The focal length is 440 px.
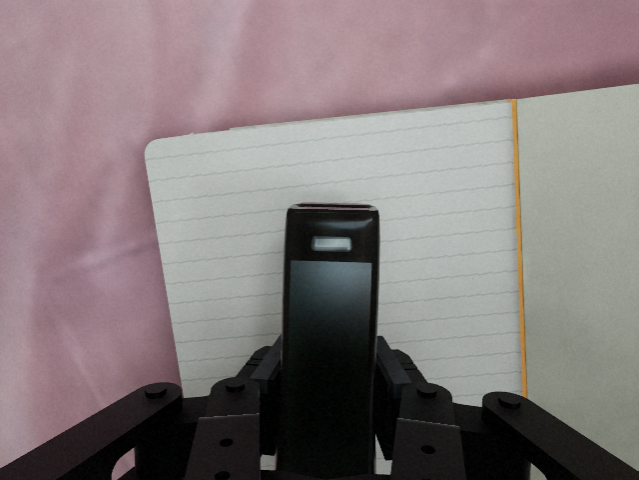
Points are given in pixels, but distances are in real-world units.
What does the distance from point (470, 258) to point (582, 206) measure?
4.2 centimetres

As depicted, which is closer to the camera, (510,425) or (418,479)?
(418,479)

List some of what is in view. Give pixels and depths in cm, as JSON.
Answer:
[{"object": "black desk stapler", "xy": [332, 256], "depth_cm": 11.7}]

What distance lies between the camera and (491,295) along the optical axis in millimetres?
167

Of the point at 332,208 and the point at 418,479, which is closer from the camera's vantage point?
the point at 418,479

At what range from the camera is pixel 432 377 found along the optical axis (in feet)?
0.56

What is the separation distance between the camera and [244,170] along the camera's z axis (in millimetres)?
164

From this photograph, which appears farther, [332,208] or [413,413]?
[332,208]

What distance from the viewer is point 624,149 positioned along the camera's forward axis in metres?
0.15

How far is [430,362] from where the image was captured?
0.17 metres

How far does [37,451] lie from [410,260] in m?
0.12

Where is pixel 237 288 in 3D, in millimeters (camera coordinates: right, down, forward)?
(-32, 19, 171)

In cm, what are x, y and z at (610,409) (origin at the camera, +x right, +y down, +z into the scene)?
(10.9, 6.3, 16.5)

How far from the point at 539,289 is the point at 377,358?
7.3cm

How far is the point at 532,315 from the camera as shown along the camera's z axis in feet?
0.54

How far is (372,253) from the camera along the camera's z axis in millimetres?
117

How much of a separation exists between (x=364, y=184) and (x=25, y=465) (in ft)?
0.41

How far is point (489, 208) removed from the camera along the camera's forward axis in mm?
162
